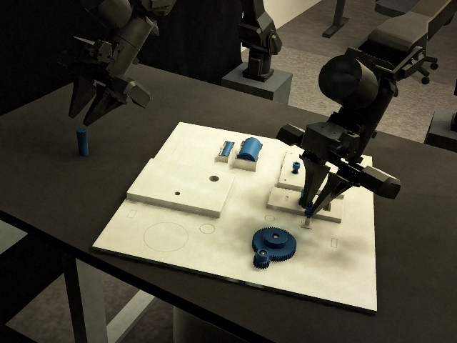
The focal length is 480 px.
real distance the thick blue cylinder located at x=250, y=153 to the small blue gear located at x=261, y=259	24.2 centimetres.
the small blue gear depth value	63.5 centimetres.
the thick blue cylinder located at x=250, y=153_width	3.3 centimetres.
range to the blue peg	83.0 centimetres.
